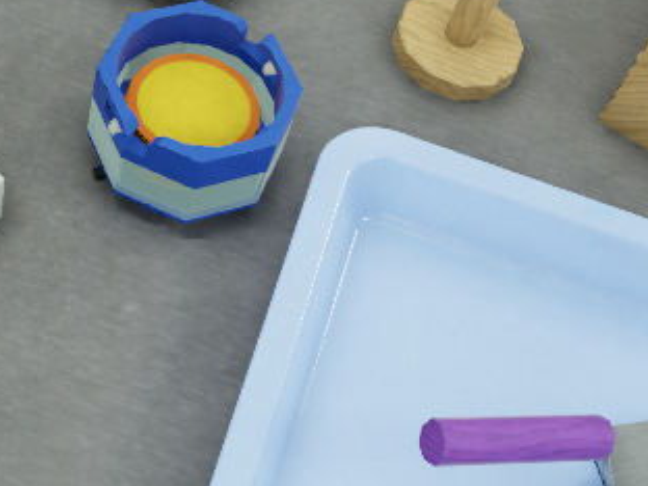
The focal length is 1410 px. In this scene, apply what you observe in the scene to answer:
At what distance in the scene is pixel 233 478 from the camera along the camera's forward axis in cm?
48.7

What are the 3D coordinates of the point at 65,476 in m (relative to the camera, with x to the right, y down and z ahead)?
(-0.094, 0.085, 0.507)

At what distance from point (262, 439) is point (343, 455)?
4.9 centimetres

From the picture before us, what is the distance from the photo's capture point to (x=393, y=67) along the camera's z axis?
2.142 feet

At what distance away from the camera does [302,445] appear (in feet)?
1.752

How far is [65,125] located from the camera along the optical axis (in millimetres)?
592

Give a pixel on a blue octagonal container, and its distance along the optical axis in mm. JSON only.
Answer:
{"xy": [221, 175], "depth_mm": 545}

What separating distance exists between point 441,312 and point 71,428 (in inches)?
6.34

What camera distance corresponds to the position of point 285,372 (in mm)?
515

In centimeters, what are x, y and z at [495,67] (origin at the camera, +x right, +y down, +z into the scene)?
(7.7, -8.0, 65.1)

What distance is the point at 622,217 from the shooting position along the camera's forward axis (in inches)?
23.34

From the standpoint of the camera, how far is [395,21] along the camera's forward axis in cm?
66.9

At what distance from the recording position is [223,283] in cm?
56.8

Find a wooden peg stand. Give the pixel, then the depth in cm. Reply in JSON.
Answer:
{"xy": [464, 46], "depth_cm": 65.2}

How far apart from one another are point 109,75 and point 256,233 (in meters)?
0.092
